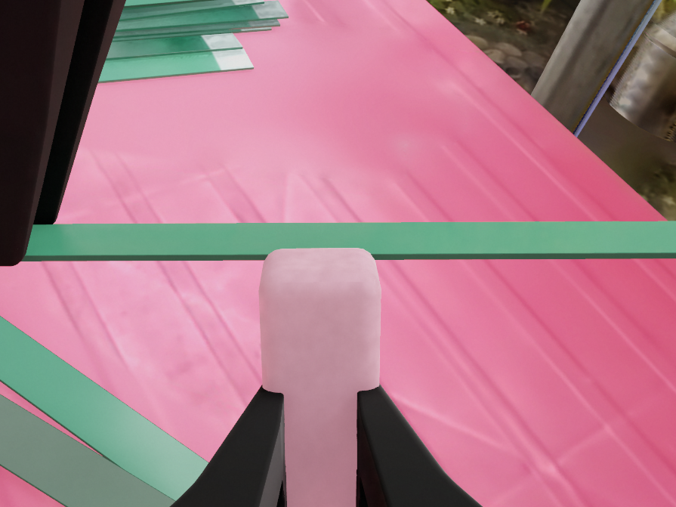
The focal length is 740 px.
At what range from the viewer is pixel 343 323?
10.1 cm

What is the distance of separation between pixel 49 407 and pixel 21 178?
0.136 metres

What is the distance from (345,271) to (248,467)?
3.1 cm

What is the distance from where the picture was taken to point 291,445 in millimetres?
108

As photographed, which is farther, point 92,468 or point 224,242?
point 92,468

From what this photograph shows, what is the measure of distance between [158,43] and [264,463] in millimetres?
342

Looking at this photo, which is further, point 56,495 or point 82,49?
point 56,495

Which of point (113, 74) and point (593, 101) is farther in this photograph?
point (593, 101)

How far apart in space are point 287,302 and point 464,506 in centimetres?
3.7

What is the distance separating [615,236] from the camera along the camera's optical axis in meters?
0.159

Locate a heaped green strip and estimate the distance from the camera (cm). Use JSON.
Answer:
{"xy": [215, 63], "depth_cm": 38.6}

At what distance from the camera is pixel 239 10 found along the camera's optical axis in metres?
0.414

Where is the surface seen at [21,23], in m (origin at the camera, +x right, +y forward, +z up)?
(-0.050, 0.116, 0.037)

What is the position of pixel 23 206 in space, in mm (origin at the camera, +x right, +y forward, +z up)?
(-60, 140, 9)

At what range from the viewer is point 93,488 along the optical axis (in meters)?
0.234

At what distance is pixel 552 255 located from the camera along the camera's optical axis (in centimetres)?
15.1

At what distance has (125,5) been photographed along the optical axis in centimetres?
38.3

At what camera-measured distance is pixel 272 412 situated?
3.84 inches
